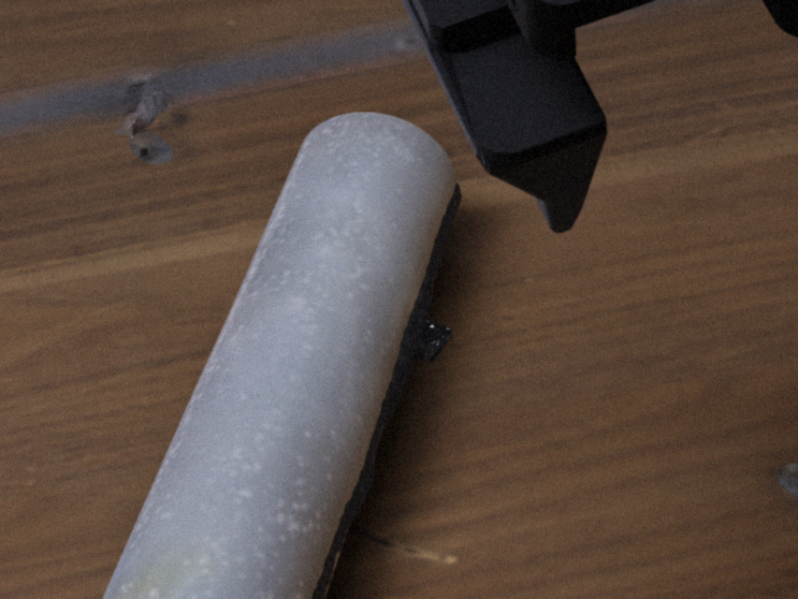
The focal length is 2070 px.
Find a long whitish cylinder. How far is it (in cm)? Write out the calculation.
Location: (360, 189)
Edges: (216, 342), (389, 418)
Size in pixels = sqrt((389 - 216)^2 + (418 - 342)^2) = 189 px
Physical size ≈ 4.5 cm
Depth = focal length * physical size / size in pixels = 2070 * 4.5 / 189 = 49.3 cm
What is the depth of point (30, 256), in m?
0.588
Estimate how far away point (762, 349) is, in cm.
53.4
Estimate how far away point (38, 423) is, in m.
0.539
